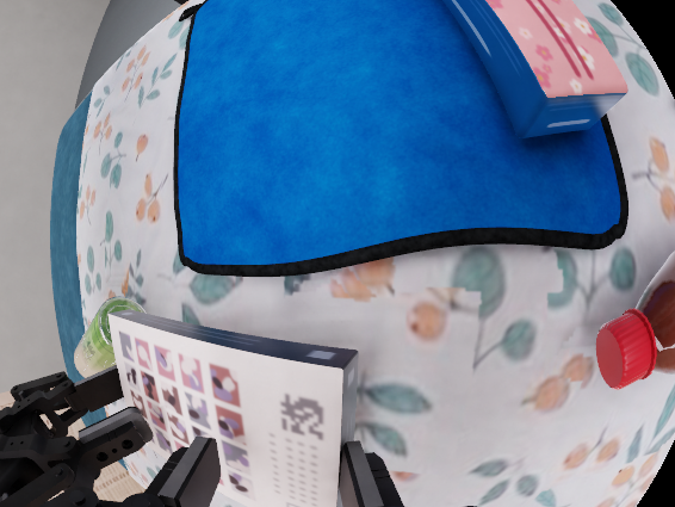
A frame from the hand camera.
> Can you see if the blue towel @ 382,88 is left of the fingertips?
no
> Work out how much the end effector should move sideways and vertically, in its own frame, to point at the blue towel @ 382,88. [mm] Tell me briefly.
You'd move 53 millimeters right and 171 millimeters up.
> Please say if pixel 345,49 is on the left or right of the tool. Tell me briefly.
For pixel 345,49, it's right.
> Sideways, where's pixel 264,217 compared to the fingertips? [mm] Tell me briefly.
Just about 13 millimeters left.
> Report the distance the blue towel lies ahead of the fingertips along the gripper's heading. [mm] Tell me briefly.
I'd say 44 millimeters.
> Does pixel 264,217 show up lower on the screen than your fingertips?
No.
